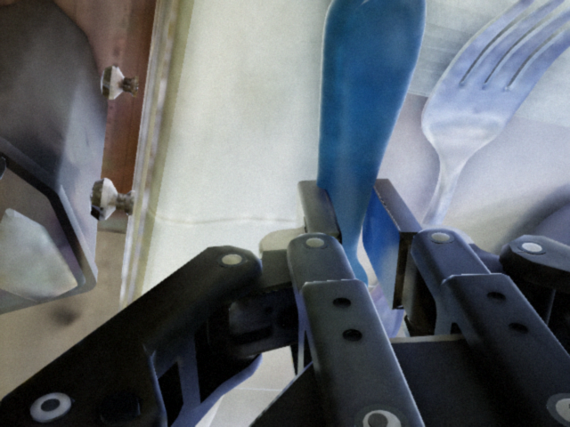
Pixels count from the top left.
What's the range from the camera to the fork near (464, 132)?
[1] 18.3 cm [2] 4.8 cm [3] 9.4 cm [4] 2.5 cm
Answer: 1
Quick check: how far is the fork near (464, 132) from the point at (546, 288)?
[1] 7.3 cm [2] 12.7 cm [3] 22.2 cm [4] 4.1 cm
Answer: 1
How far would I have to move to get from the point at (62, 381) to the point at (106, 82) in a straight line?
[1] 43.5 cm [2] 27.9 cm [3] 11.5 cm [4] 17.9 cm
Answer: 1
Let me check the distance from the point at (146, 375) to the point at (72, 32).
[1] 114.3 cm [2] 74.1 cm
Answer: 1
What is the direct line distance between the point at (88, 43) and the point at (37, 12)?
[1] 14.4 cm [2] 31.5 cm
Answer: 1
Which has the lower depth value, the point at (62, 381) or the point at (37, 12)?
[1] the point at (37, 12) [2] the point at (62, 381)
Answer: 2
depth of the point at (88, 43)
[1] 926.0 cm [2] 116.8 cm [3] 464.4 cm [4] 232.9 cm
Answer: 2
